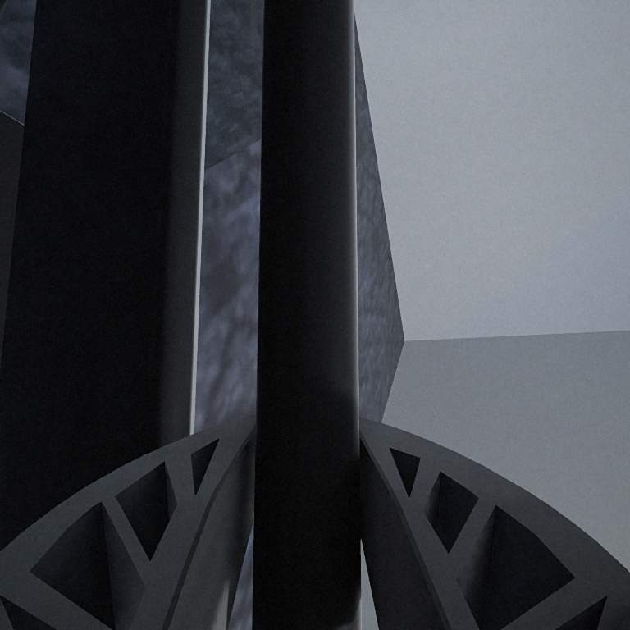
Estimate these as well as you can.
Depth reading at pixel [502, 550]? Tell me briefly.
=> About 77 mm.
So which is further, pixel [68, 232] or pixel [276, 89]? Tell me briefly.
=> I think pixel [68, 232].
How far from the camera would you say pixel [8, 384] is? Tell me briefly.
=> It's 215 mm away.
Based on this photo, what's the distance between pixel [8, 384] and pixel [68, 232]? Tell me briefly.
=> About 67 mm apart.
Pixel [94, 487] or pixel [170, 390], which one's closer? Tell me briefly.
=> The nearer one is pixel [94, 487].
Check whether the distance from the camera to pixel [92, 555] is below 200 mm. (Y/N)
=> Y
